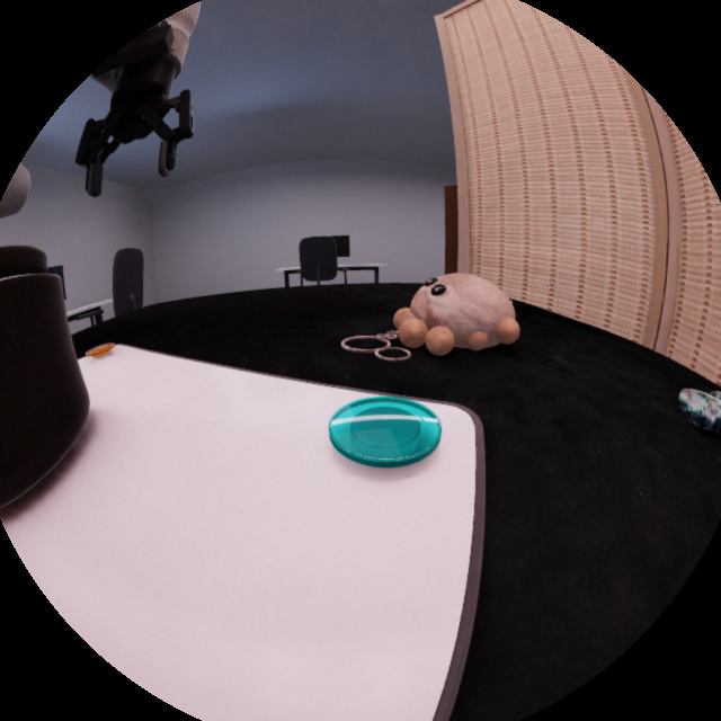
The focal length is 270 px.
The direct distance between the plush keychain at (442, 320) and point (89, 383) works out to 8.8 inches.
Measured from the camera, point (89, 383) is 4.2 inches away.
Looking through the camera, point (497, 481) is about 2.4 inches away.
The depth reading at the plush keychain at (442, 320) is 6.1 inches.
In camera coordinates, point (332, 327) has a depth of 8.6 inches.
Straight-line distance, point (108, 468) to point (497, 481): 4.5 inches.
